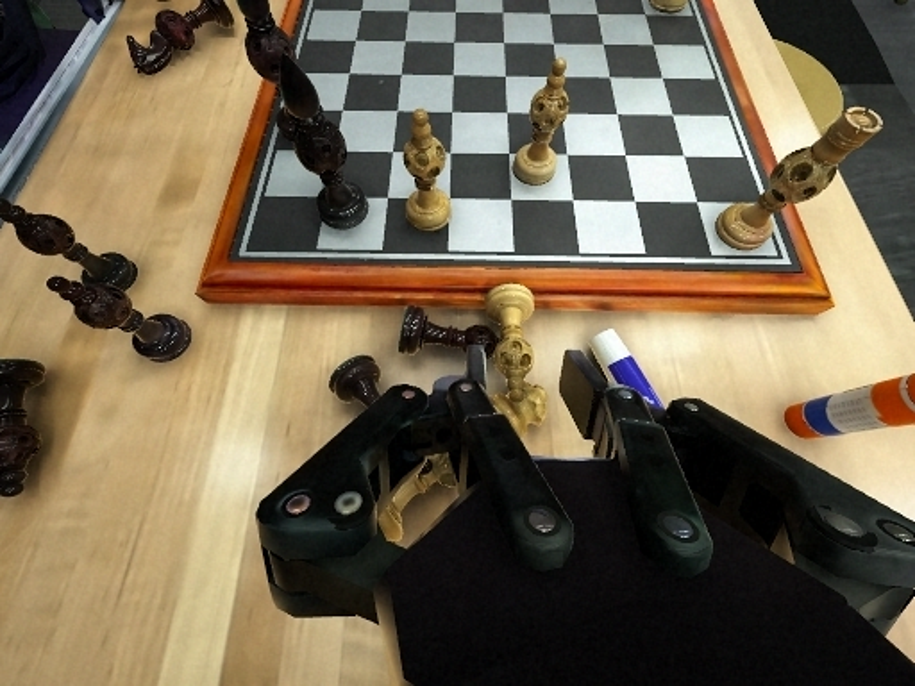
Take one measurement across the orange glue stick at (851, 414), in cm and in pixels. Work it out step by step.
Real size ~ 2.0 cm
Edge pixels: (847, 389), (854, 432)
Size in the image = sqrt((854 - 847)**2 + (432 - 389)**2) = 44 px
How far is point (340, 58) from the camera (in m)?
0.288
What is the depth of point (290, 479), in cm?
8.0
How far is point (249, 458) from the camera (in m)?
0.198
